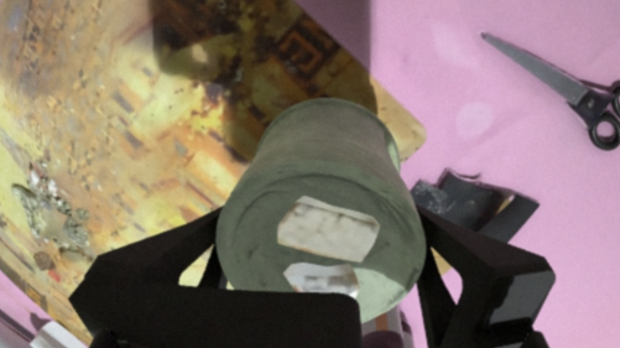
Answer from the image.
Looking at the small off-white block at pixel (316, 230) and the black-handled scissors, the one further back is the black-handled scissors.
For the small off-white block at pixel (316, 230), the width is 2 cm.
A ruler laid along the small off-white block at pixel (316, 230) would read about 3 cm.
